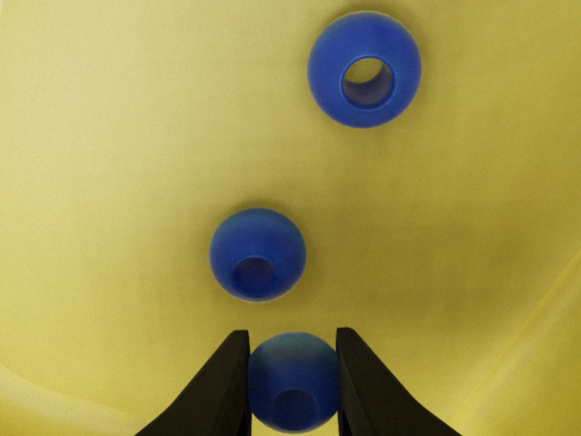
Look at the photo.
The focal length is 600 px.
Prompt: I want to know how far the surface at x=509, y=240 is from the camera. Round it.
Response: 0.12 metres.

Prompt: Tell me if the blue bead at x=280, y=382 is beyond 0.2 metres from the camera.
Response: no

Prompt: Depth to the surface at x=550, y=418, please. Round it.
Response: Estimated at 0.13 metres.

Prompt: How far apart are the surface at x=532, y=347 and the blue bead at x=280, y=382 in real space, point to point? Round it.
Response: roughly 0.07 metres

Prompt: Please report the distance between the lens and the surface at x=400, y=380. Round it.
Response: It's about 0.14 metres away.

